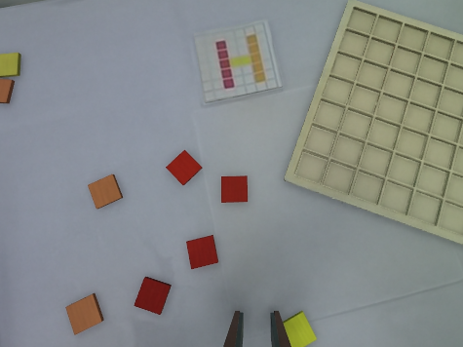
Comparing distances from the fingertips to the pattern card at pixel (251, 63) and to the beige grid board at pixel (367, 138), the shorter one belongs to the beige grid board.
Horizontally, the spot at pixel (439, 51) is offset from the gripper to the right.
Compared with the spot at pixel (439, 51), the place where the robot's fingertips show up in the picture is lower.
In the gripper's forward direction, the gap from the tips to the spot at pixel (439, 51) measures 1.7 cm.
